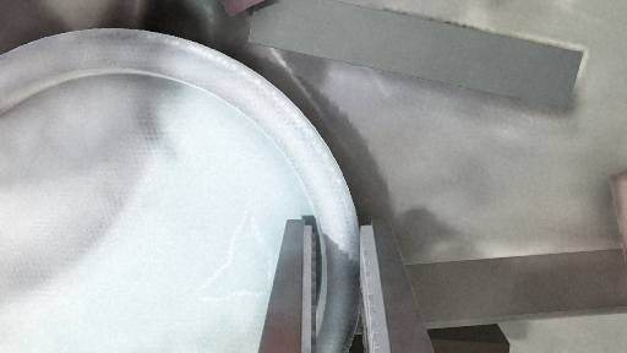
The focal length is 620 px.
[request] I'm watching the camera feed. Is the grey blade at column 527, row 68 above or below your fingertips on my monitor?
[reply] above
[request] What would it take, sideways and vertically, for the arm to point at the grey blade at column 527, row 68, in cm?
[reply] right: 6 cm, up: 4 cm
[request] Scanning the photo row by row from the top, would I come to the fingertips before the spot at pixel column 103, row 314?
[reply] yes
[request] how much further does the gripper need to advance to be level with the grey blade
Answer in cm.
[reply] 4 cm
